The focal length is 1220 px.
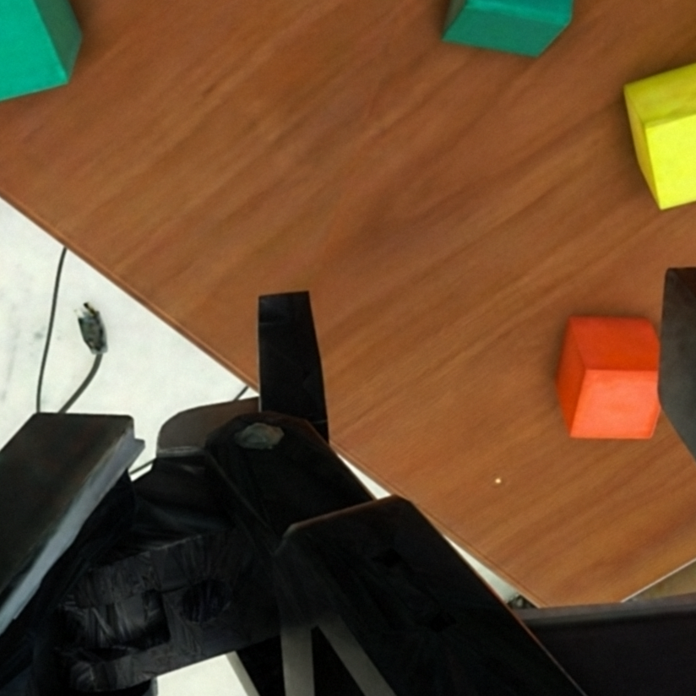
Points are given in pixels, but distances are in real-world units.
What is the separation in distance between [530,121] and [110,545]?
0.277 metres

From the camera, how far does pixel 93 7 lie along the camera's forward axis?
0.337 meters

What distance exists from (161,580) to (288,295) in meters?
0.054

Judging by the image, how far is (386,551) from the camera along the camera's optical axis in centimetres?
9.8

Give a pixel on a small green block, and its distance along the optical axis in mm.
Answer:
(487, 1), 320 mm

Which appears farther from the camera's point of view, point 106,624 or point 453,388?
point 453,388

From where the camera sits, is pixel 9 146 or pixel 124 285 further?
pixel 124 285

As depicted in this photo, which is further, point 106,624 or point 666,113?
point 666,113

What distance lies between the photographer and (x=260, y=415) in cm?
12.8

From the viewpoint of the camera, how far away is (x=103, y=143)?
0.364 m

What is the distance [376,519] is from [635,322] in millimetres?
325

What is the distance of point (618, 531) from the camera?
48.3 centimetres

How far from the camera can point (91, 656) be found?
12.0 cm

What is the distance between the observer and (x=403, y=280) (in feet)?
1.315

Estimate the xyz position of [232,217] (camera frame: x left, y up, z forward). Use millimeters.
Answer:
(36, 41, 383)

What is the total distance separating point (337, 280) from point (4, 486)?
0.293m

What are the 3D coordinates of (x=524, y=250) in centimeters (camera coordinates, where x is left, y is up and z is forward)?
(-5.8, 3.2, 39.6)

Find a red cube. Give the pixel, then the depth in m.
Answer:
(617, 366), 0.393 m

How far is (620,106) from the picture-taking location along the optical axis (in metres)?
0.364
